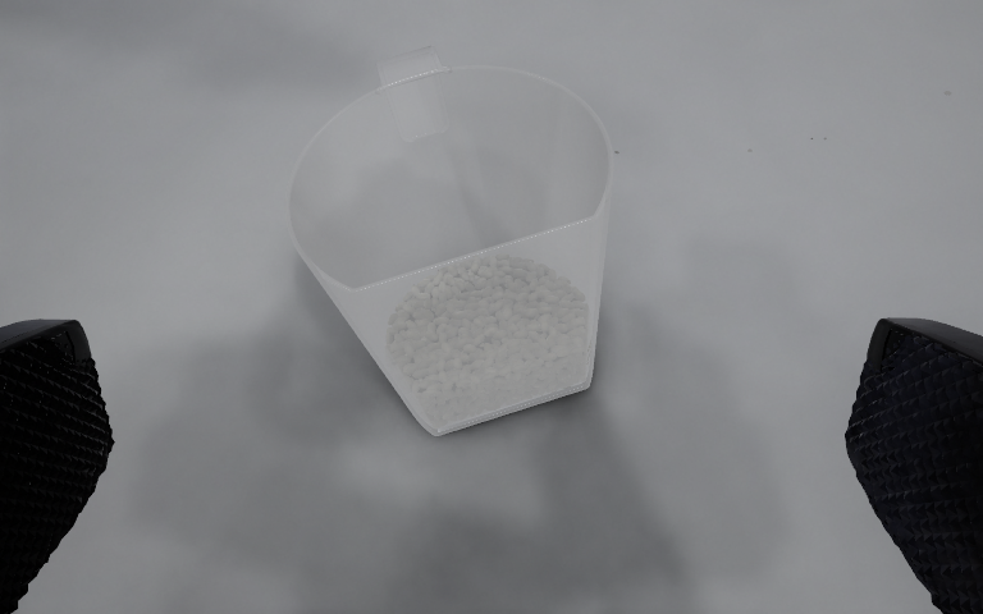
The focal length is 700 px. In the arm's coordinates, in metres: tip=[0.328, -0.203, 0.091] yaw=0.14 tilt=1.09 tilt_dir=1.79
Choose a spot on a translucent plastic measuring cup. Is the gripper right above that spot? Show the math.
Translucent plastic measuring cup: pixel (429, 205)
Where the gripper would land: (539, 574)
Gap right in the image ≈ -0.024 m
Gap up in the image ≈ 0.091 m
Image right, in the arm's axes = (cos(yaw), sin(yaw)) = (cos(0.14), sin(0.14)) = (0.990, 0.140)
Image up, in the arm's axes = (-sin(yaw), cos(yaw)) = (-0.140, 0.990)
Move = gap right * image right + gap up * image up = -0.024 * (0.990, 0.140) + 0.091 * (-0.140, 0.990) = (-0.037, 0.087) m
Target = tip + move = (0.328, -0.203) + (-0.037, 0.087) = (0.291, -0.116) m
Length of the move = sqrt((-0.037)^2 + 0.087^2) = 0.095 m
Lined up (within 0.02 m)? 0.095 >= 0.02, so no
